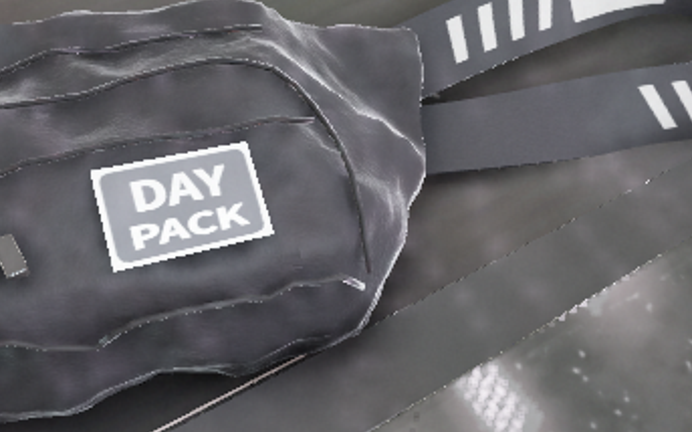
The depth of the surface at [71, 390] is 27.3 cm.
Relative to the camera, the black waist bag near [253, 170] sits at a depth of 27.7 cm.
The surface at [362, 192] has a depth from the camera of 29.1 cm.
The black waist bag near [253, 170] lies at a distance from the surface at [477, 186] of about 11.8 cm.
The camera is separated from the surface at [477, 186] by 36.1 cm.
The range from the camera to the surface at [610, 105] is 38.2 cm.
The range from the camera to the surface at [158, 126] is 28.8 cm.
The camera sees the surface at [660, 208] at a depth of 36.1 cm.
